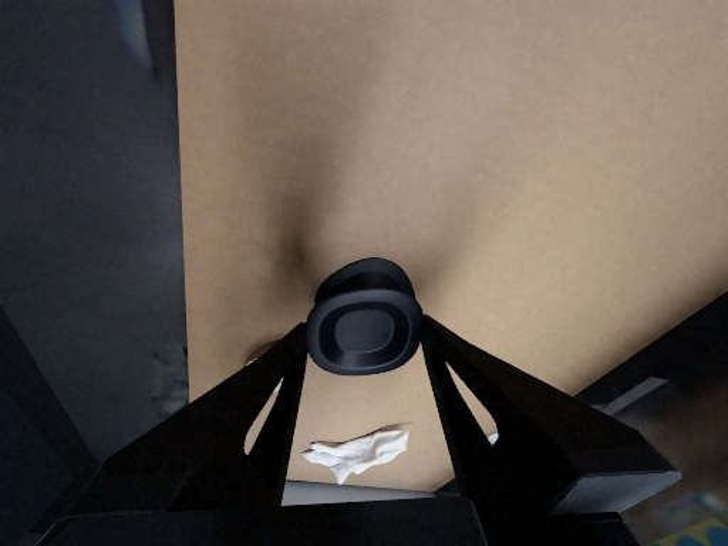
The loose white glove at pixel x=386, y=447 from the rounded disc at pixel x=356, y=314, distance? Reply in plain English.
Taking depth into account, the loose white glove at pixel x=386, y=447 and the rounded disc at pixel x=356, y=314 are 7.2 inches apart.

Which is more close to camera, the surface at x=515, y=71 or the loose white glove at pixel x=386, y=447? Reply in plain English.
In this photo, of the surface at x=515, y=71 and the loose white glove at pixel x=386, y=447, the one closer to the camera is the surface at x=515, y=71.

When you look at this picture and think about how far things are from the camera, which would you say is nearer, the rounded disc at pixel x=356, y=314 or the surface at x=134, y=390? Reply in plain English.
For the rounded disc at pixel x=356, y=314 versus the surface at x=134, y=390, closer to the camera is the rounded disc at pixel x=356, y=314.

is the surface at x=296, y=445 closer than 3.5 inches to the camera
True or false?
false

